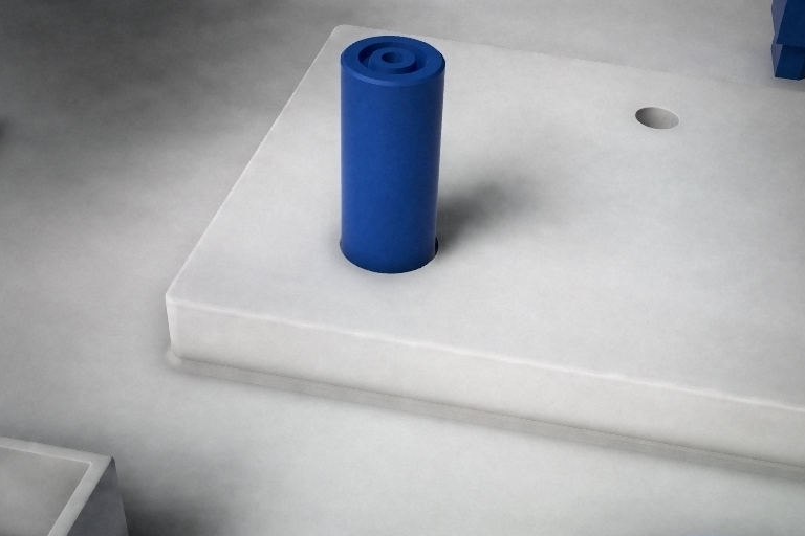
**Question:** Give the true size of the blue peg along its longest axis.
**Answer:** My estimate is 3.9 cm.

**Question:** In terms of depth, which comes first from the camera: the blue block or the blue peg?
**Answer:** Pretty sure it's the blue peg.

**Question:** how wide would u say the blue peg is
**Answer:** Approximately 1.6 cm.

